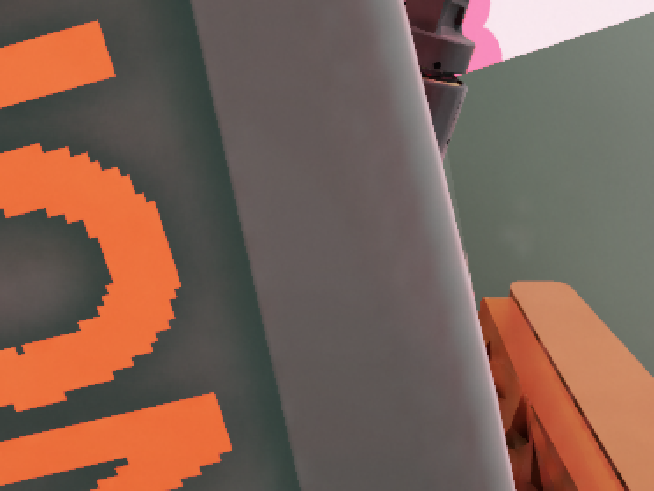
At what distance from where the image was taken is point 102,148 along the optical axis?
30 millimetres

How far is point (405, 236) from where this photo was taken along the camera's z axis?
0.03 metres

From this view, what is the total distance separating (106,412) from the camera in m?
0.03

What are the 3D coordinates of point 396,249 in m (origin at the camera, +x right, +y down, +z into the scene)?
(0.002, 0.000, 0.030)

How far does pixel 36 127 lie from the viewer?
0.03m

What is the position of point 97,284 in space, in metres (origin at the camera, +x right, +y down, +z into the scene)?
(-0.008, 0.001, 0.032)

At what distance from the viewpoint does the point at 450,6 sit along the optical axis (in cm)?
60.9

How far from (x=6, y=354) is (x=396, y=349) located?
0.53 inches

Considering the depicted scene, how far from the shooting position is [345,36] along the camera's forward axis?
1.09 inches

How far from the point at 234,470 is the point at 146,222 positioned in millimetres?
11

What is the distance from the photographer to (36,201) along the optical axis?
1.13 inches

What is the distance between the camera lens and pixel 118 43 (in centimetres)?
2.9

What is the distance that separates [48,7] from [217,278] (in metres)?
0.01

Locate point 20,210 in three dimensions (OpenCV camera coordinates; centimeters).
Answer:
(-1.0, -0.1, 2.9)

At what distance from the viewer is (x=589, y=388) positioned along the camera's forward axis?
0.05 meters
